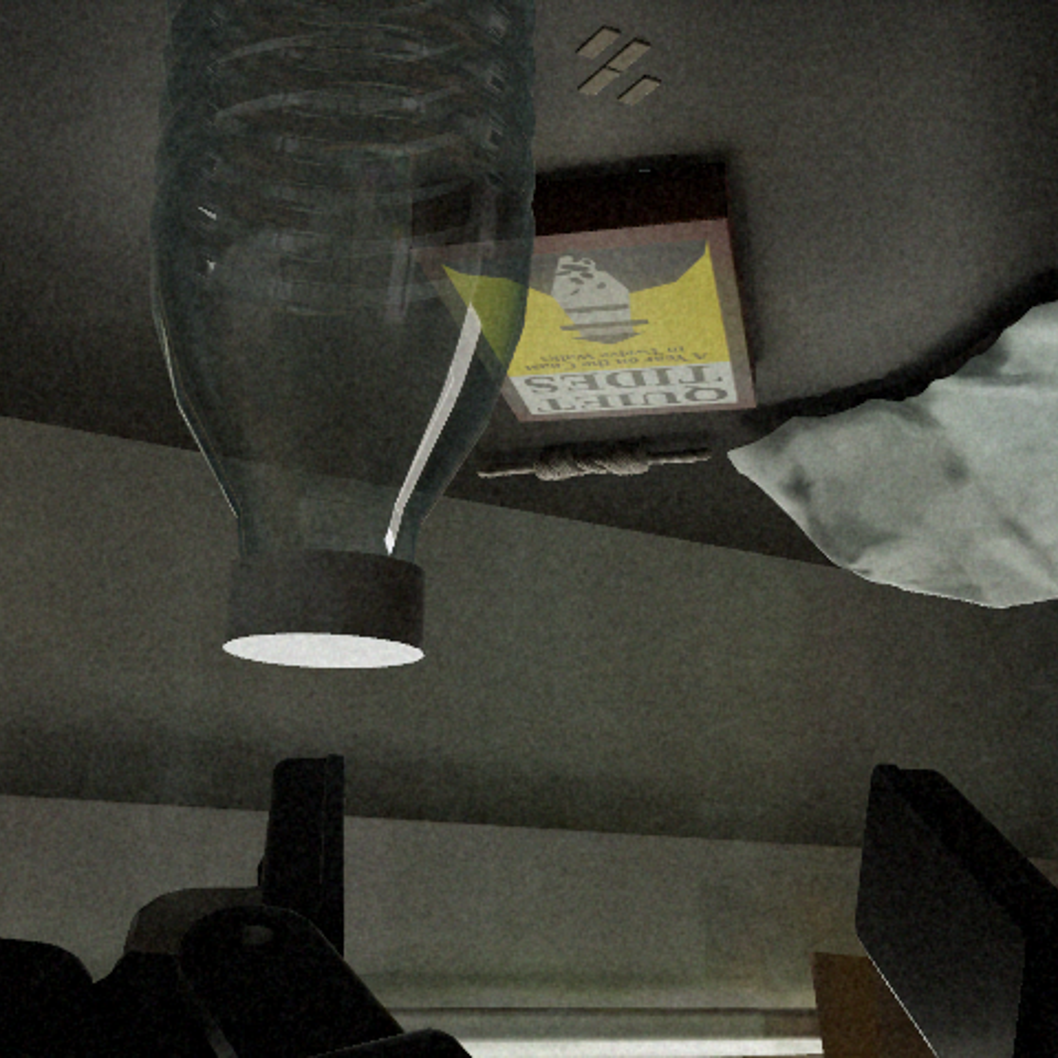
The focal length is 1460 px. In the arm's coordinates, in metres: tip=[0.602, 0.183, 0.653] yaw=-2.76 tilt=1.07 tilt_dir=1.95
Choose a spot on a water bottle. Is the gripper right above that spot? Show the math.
Water bottle: pixel (320, 162)
Where the gripper would land: above the image
Offset right in the image ≈ -0.036 m
Offset up in the image ≈ -0.014 m
Image right, in the arm's axes = (cos(yaw), sin(yaw)) = (cos(-2.76), sin(-2.76)) = (-0.928, -0.372)
Image up, in the arm's axes = (-sin(yaw), cos(yaw)) = (0.372, -0.928)
Move = offset right × image right + offset up × image up = -0.036 × (-0.928, -0.372) + (-0.014) × (0.372, -0.928) = (0.028, 0.026) m
New position = tip + move = (0.602, 0.183) + (0.028, 0.026) = (0.630, 0.209) m
Distance to move = √(0.028² + 0.026²) = 0.038 m
Lined up (within 0.02 m)? 0.038 ≥ 0.02, so no
